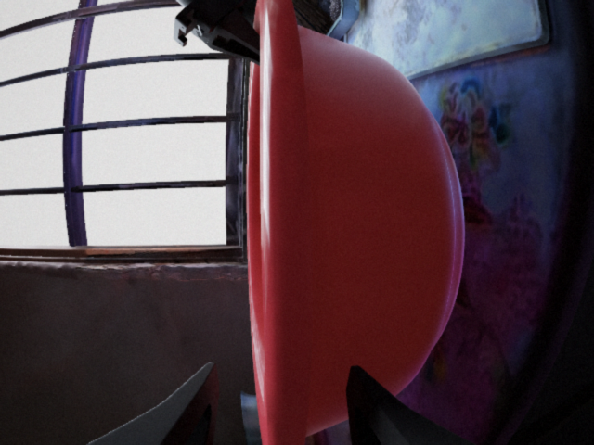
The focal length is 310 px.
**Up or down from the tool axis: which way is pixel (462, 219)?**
The gripper should go up.

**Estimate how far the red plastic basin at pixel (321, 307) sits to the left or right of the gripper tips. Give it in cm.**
Probably 1.3 cm to the right.

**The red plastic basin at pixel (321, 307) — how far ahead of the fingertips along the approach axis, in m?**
0.007 m more.

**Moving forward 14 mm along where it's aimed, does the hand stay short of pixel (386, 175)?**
yes

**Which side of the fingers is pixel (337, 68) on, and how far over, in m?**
For pixel (337, 68): 0.025 m to the right.

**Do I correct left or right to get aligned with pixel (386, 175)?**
Easy: right.

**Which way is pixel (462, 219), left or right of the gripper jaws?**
Right.

